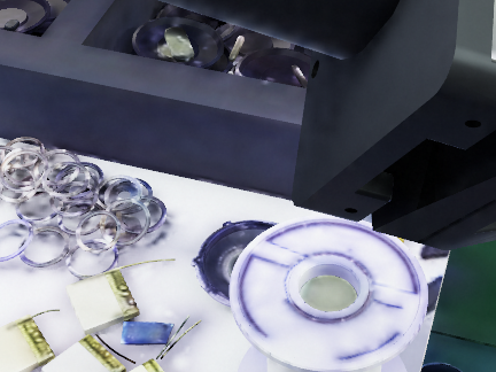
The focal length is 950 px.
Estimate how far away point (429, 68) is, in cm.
14.1
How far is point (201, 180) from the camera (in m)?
0.419
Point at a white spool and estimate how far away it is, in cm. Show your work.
Pixel: (303, 301)
Opposite edges: (250, 343), (409, 343)
Size in the image = 409 - 250 = 159 px
Physical size ~ 4.8 cm
Distance from the camera = focal length * physical size / size in the image = 950 * 4.8 / 159 = 28.7 cm
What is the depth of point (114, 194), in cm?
40.9
